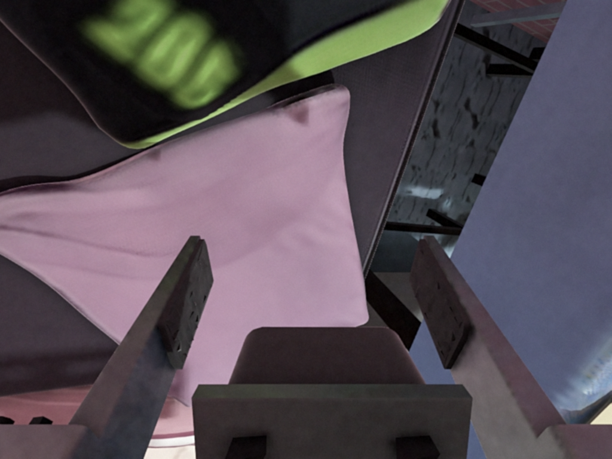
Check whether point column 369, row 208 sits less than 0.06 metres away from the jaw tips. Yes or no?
no
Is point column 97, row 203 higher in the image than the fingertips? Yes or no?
Yes.
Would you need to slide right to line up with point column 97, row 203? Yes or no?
no
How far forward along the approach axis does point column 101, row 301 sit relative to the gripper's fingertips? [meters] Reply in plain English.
Something like 0.039 metres.
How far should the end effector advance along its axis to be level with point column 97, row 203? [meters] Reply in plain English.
Still 0.053 metres.
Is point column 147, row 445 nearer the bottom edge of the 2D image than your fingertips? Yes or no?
Yes.
